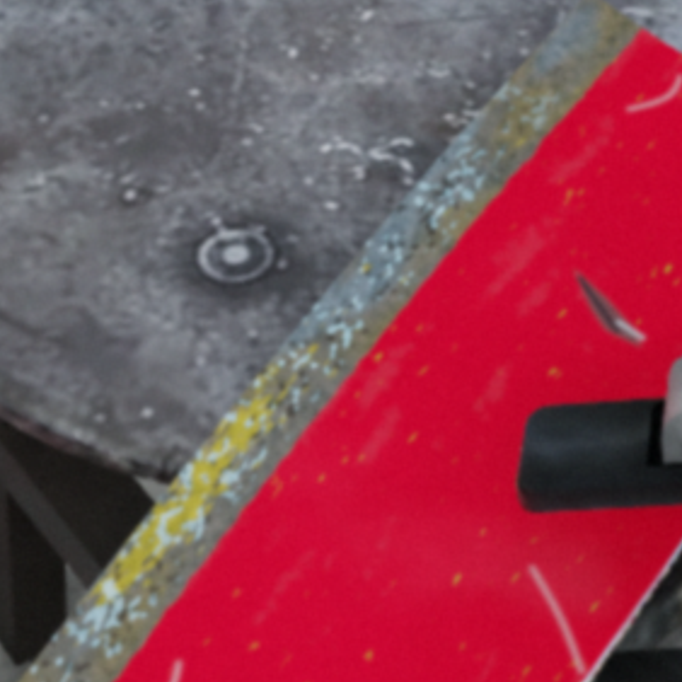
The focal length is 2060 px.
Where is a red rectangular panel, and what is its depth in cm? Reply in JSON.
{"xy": [591, 226], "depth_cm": 42.6}
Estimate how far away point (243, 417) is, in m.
0.395
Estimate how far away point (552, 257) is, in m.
0.420
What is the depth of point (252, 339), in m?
0.415
